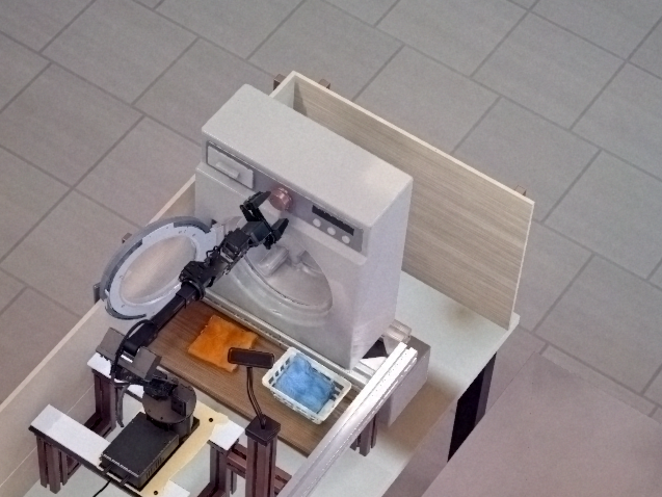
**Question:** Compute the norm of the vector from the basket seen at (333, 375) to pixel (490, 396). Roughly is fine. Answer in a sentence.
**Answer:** Measured point to point, the basket seen at (333, 375) and pixel (490, 396) are 1.2 m apart.

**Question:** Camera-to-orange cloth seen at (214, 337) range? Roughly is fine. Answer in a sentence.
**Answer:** Relative to the camera, the orange cloth seen at (214, 337) sits at a depth of 4.5 m.

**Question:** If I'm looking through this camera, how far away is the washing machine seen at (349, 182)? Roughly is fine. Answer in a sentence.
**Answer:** The range from the camera to the washing machine seen at (349, 182) is 4.2 m.

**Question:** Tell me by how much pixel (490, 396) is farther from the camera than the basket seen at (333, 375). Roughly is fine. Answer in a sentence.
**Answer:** Pixel (490, 396) sits deeper in the scene than the basket seen at (333, 375), by 1.1 m.

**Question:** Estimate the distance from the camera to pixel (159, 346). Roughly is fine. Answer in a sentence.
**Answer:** Measured from the camera, pixel (159, 346) is 4.5 m away.

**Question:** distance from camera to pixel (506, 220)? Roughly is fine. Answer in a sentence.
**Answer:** The distance from the camera to pixel (506, 220) is 4.5 m.

